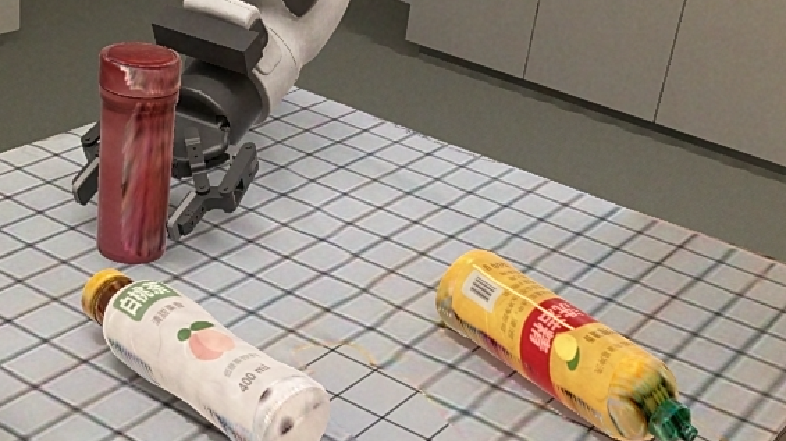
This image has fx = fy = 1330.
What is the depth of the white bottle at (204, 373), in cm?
87.6
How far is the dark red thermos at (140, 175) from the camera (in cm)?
103.4
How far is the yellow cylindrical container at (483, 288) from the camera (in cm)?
96.7
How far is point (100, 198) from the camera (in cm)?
105.9
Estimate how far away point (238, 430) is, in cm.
83.7
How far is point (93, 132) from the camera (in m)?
1.121
